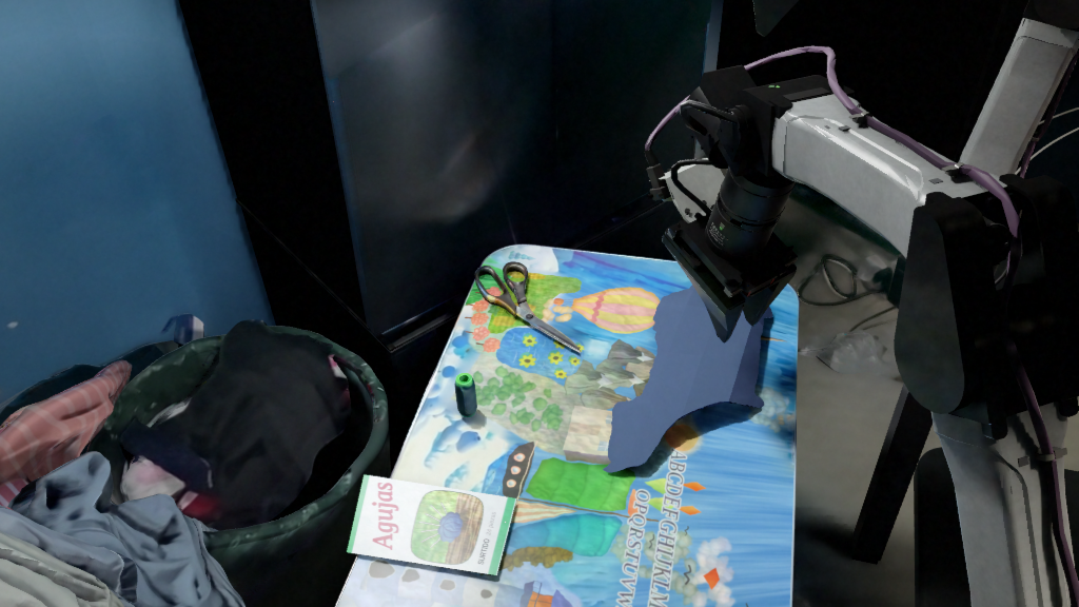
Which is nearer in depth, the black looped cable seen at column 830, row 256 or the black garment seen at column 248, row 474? That's the black garment.
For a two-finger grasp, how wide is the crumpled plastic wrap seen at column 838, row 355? I'd estimate 0.09 m.
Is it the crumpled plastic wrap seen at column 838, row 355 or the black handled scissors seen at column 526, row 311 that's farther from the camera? That's the crumpled plastic wrap.
